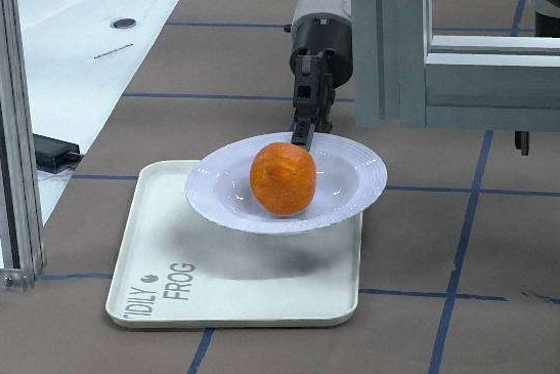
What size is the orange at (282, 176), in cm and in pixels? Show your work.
Physical size ≈ 8.0 cm
Edge pixels: (282, 142), (282, 216)
Apparent size = 216 − 142 = 74 px
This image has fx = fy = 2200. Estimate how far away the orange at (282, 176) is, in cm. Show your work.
Depth = focal length × physical size ÷ apparent size = 2200 × 8.0 ÷ 74 = 237.8 cm
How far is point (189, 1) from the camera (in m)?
3.114
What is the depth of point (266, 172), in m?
2.361
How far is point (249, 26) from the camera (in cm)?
301.7
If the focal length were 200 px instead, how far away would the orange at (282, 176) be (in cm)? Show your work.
Depth = focal length × physical size ÷ apparent size = 200 × 8.0 ÷ 74 = 21.6 cm
